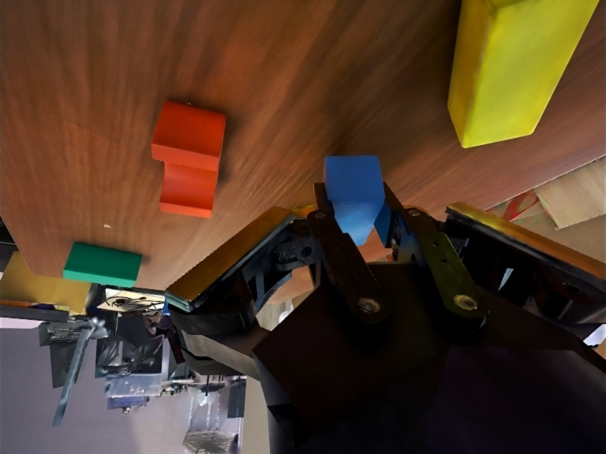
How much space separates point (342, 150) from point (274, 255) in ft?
0.283

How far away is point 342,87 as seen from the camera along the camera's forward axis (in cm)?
13.9

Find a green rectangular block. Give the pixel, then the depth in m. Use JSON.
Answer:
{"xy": [103, 264], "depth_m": 0.283}

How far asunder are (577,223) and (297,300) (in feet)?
1.220

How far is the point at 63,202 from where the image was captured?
220 millimetres

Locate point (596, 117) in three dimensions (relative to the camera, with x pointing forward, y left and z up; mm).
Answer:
(158, -158, 59)

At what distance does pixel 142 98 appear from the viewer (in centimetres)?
14.2

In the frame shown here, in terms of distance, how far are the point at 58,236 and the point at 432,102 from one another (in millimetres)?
322

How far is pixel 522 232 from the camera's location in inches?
4.09

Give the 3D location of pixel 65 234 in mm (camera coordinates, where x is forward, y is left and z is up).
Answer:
(266, 215, -7)

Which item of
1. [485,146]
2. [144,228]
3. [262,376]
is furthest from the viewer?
[144,228]

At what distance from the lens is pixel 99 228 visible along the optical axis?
257 mm

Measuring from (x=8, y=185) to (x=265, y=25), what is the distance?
212 millimetres

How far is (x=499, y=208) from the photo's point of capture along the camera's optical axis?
25.3 centimetres

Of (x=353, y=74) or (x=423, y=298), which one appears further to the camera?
(x=353, y=74)

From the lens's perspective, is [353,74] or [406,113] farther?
[406,113]

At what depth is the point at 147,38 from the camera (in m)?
0.118

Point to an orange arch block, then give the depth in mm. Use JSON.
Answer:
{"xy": [181, 130], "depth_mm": 137}

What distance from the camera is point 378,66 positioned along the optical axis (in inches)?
5.13
